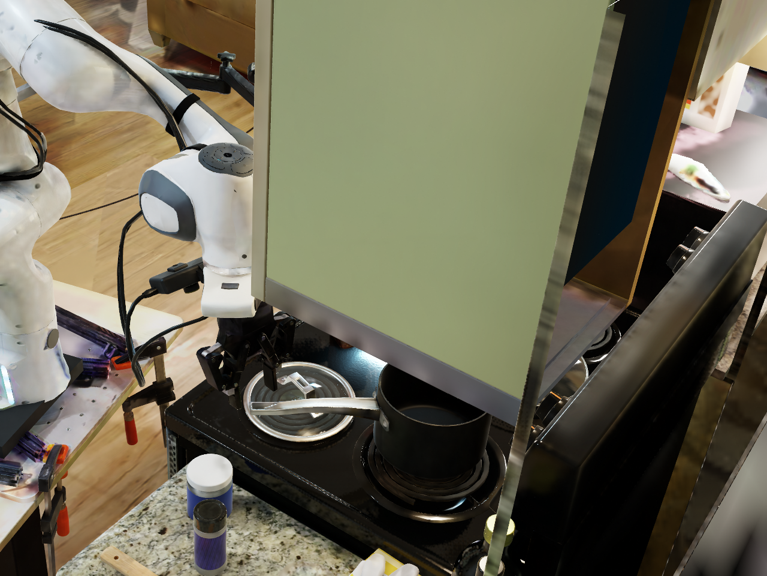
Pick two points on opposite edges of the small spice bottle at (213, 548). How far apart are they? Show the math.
Real size ≈ 4.4 cm
Opposite edges: (194, 548), (226, 548)
Apparent size = 226 - 194 = 32 px
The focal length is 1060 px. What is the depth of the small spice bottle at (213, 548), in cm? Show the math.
Depth = focal length × real size / apparent size = 1060 × 4.4 / 32 = 145.8 cm
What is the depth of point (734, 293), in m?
1.74
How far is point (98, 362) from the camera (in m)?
1.96
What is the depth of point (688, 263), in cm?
159.9
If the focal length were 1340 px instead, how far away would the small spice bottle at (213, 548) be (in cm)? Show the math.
Depth = focal length × real size / apparent size = 1340 × 4.4 / 32 = 184.3 cm
